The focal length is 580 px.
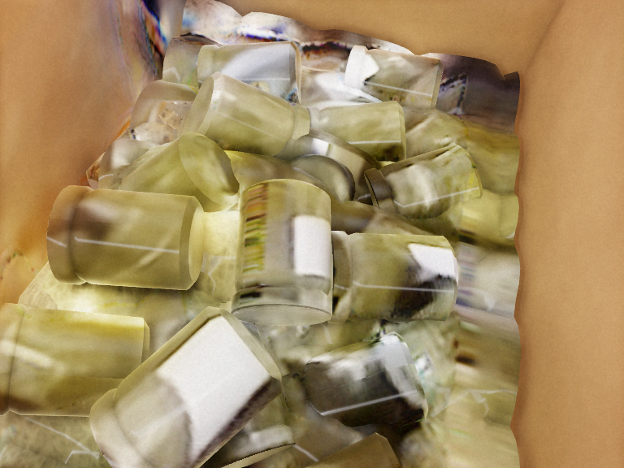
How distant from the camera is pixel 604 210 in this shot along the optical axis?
453 mm

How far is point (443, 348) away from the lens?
52.7cm

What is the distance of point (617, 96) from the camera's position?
1.538 feet

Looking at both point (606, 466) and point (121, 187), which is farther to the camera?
point (121, 187)

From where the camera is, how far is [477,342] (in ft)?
1.749

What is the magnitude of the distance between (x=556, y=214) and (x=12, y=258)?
516mm

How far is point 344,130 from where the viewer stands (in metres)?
0.664

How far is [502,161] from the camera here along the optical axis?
2.167ft

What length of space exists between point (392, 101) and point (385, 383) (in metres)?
0.350

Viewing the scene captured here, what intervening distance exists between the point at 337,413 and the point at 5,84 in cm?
38.6

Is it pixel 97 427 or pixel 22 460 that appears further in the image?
pixel 22 460

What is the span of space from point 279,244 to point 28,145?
0.860 feet

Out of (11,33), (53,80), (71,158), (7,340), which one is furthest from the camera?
(71,158)

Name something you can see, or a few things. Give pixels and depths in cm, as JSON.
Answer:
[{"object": "jar", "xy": [197, 374], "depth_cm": 38.9}]

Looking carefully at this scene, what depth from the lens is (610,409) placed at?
0.392m

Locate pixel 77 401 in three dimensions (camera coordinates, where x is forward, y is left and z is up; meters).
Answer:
(0.450, 0.181, -0.130)

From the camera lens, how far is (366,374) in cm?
49.7

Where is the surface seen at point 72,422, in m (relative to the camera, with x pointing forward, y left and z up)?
(0.497, 0.204, -0.161)
